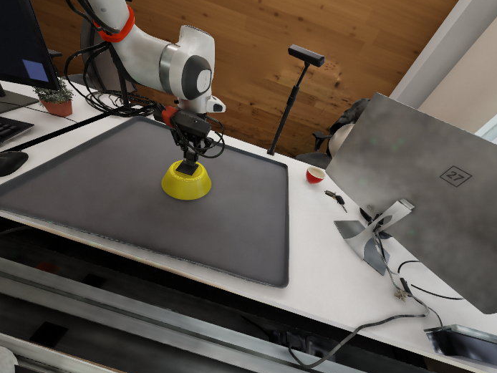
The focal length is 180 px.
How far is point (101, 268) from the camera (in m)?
0.622
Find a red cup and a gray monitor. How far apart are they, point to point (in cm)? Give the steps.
Red cup: pixel (313, 177), depth ~ 85.6 cm
Gray monitor: pixel (425, 207), depth ~ 53.0 cm
Gap in the image plane ~ 23.9 cm
Depth gap = 85.6 - 53.0 = 32.6 cm
Straight-line distance = sqrt(gap in the image plane**2 + depth gap**2) = sqrt(23.9**2 + 32.6**2) = 40.4 cm
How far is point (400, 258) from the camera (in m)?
0.690
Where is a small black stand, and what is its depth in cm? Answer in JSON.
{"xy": [185, 165], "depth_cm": 63.4}
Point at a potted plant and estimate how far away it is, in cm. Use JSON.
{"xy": [51, 102], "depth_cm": 70.8}
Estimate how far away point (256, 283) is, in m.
0.478
